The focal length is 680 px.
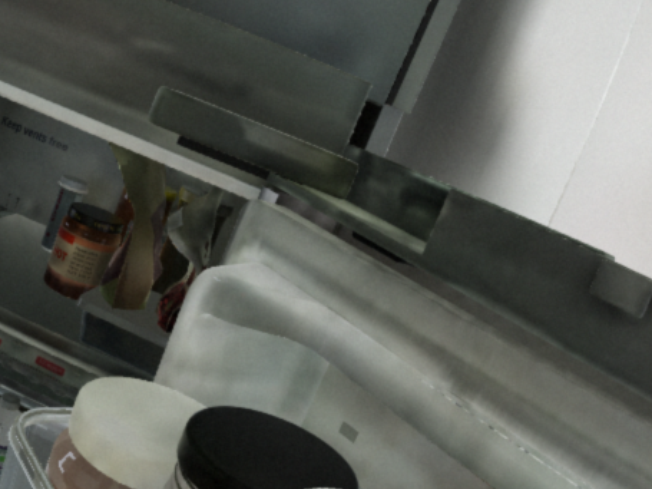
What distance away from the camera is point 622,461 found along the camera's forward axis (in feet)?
0.705

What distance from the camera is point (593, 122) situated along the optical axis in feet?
2.944

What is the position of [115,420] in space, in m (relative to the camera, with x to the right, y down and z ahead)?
(-0.088, 0.074, 0.271)

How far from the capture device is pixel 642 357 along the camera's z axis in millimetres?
229

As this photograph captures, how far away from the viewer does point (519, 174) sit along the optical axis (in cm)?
90.9

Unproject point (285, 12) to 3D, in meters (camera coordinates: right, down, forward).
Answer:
(-0.030, -0.173, 0.487)

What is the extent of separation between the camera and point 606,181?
2.996 ft

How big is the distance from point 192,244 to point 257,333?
34.2 cm

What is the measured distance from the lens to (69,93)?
0.451 metres

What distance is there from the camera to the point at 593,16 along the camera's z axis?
0.861m

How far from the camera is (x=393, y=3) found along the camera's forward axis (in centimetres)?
48.7

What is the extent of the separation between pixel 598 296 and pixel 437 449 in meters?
0.149

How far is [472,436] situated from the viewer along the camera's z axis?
0.253 meters

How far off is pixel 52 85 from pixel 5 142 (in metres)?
0.700

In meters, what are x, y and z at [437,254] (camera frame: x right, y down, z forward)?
(0.051, 0.005, 0.306)
